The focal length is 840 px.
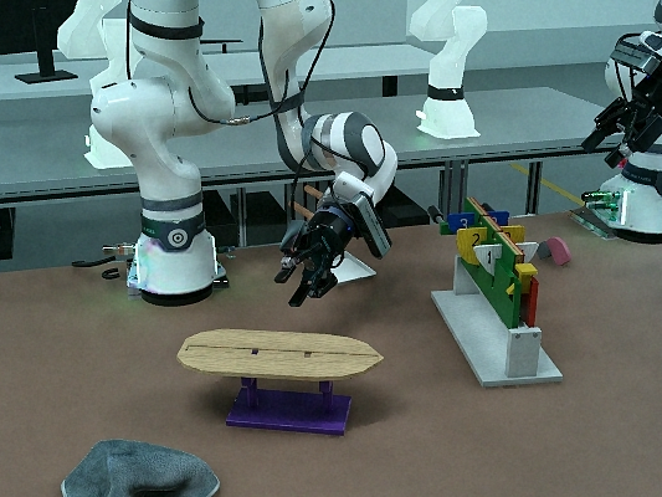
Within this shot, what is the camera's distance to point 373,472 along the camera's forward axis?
1.11 m

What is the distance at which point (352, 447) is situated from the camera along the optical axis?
115.8 centimetres

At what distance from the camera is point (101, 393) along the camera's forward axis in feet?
4.22

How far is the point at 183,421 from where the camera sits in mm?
1216

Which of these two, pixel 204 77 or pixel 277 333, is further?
pixel 204 77

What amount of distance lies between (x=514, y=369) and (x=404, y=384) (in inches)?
6.79

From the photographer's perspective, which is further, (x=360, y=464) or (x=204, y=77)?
(x=204, y=77)

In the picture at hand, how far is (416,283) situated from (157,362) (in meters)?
0.55

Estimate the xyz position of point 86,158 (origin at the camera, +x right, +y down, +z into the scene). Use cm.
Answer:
(-72.6, -26.7, 248.5)

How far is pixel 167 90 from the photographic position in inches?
56.60

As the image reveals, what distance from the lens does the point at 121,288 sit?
163.7 centimetres

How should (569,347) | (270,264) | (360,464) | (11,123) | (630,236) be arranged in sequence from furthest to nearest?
(11,123)
(630,236)
(270,264)
(569,347)
(360,464)

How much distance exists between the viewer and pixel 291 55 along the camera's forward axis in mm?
1345

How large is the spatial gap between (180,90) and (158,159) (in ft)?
0.41

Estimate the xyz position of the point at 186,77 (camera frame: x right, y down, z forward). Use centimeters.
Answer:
(-24.3, -28.8, 141.4)

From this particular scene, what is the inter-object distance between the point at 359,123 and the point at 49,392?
65.4 centimetres

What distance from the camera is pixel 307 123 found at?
56.27 inches
